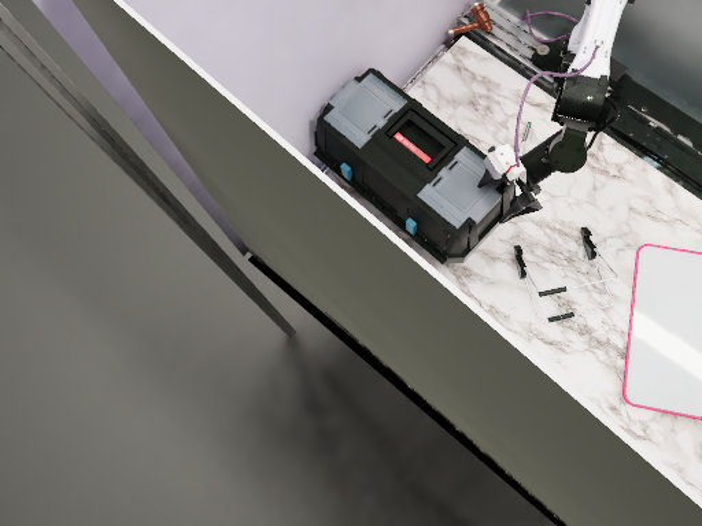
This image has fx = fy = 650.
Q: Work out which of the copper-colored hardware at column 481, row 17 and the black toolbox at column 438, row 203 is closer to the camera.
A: black toolbox
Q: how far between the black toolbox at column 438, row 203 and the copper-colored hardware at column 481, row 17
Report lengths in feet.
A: 1.9
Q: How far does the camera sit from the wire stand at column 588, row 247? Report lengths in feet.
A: 4.5
